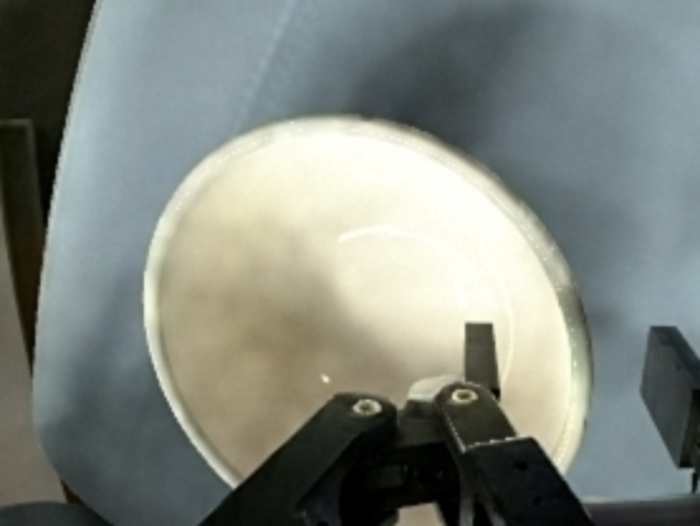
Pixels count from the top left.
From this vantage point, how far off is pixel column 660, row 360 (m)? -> approx. 0.143 meters
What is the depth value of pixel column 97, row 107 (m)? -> approx. 0.212 meters
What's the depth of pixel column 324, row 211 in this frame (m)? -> approx. 0.211 meters
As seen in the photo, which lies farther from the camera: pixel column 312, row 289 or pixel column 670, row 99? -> pixel column 312, row 289
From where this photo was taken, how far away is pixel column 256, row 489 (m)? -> approx. 0.095 meters
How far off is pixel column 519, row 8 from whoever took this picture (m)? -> approx. 0.181 meters
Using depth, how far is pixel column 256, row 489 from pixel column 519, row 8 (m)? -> approx. 0.156 meters
